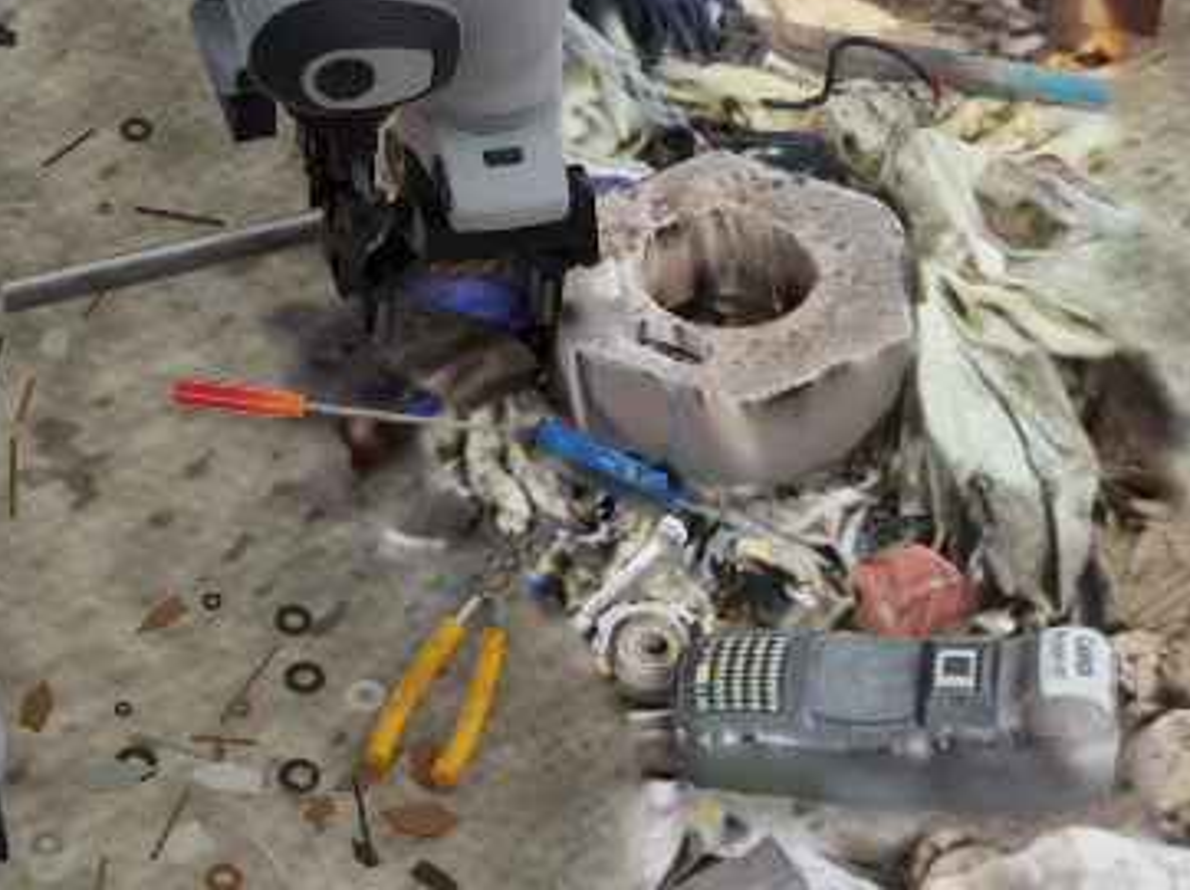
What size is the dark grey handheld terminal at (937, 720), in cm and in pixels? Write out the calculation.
Real span ~ 25.5 cm
Edge pixels: (673, 720), (1120, 720)
Span in the image = 1120 - 673 = 447 px
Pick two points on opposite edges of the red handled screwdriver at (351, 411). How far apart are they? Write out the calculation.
Real span ~ 19.2 cm
Edge pixels: (174, 390), (489, 429)
Span in the image = sqrt((489 - 174)**2 + (429 - 390)**2) = 317 px
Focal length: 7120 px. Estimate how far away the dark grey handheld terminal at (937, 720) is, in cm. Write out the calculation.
Distance = focal length * real span / span in the image = 7120 * 25.5 / 447 = 406.2 cm
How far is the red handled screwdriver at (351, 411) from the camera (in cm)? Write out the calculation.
Distance = focal length * real span / span in the image = 7120 * 19.2 / 317 = 431.2 cm
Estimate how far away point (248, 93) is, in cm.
418.7
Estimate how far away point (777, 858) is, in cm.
403.5
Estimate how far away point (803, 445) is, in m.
4.29
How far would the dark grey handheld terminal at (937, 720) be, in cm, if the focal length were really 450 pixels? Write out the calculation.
Distance = focal length * real span / span in the image = 450 * 25.5 / 447 = 25.7 cm
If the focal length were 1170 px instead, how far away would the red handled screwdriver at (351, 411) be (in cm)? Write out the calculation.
Distance = focal length * real span / span in the image = 1170 * 19.2 / 317 = 70.9 cm
